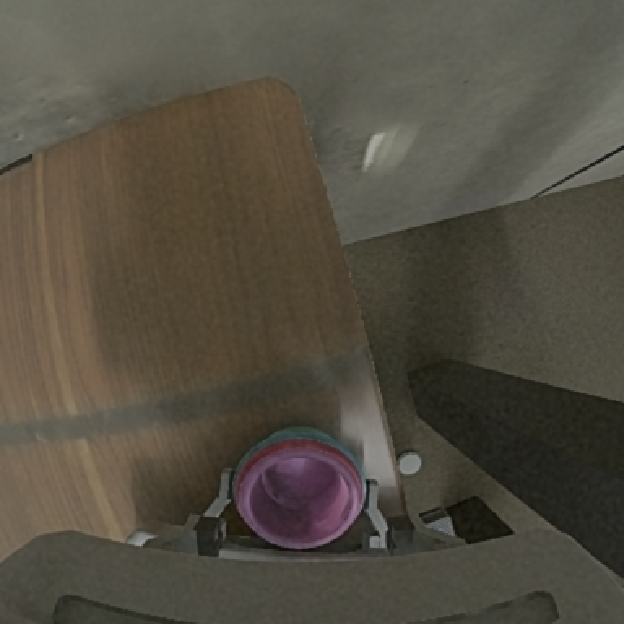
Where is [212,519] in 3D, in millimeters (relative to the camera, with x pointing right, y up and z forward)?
(-45, -98, 161)

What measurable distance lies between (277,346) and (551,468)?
42.0 centimetres

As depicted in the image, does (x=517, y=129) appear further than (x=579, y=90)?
Yes

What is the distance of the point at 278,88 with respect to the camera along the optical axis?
9.87 inches

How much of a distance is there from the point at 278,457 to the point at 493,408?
1.807ft

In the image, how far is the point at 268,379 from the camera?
0.249 m

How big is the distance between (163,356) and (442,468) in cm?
113.0

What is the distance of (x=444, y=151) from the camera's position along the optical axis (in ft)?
1.686

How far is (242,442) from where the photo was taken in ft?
0.816

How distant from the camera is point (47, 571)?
0.086 m

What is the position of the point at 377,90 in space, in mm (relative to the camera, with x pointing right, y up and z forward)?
(62, 199, 306)

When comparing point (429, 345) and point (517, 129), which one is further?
point (429, 345)

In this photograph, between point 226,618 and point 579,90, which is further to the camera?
point 579,90

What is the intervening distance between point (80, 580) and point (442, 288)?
1.158m

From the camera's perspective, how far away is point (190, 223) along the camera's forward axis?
24.8 centimetres

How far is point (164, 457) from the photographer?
247 millimetres

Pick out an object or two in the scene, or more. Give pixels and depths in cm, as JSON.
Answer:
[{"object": "pink stacking cup", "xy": [317, 442], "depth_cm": 20.0}, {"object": "purple stacking cup", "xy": [281, 498], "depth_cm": 23.5}]

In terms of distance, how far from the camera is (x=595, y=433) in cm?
38.7
